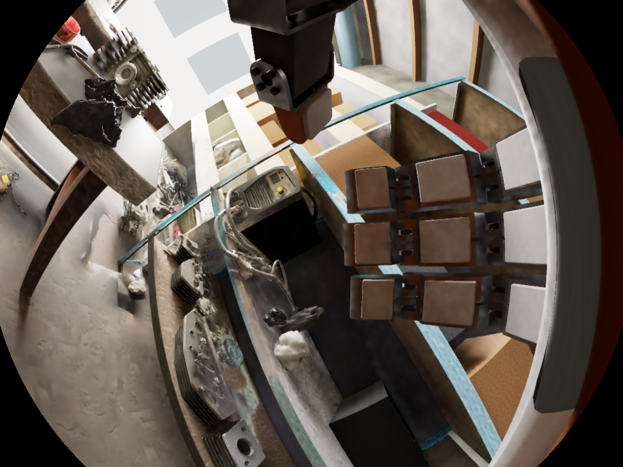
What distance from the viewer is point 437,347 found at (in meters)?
0.342

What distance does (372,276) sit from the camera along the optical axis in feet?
0.458

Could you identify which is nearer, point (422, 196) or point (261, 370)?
point (422, 196)

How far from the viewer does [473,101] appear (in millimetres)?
781

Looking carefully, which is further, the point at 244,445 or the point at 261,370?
the point at 261,370

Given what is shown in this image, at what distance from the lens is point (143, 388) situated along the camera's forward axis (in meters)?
0.497

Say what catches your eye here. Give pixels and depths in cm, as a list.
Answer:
- box [365,427]: 40.5 cm
- welding machine [288,217]: 74.8 cm
- dark cloth rag [98,125]: 15.7 cm

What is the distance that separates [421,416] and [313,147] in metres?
1.282

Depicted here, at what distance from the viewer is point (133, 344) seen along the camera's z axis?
0.582 metres

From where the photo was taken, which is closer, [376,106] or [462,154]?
[462,154]

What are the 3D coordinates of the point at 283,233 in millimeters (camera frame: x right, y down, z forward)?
(-102, -1, 801)

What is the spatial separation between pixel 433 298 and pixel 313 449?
0.431m

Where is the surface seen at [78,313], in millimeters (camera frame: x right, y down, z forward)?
(-757, 260, 408)

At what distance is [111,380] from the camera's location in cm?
39.2

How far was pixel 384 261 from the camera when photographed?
136mm

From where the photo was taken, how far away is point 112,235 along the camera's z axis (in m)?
0.736

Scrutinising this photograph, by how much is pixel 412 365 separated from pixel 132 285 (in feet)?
3.965

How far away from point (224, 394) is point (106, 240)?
800 millimetres
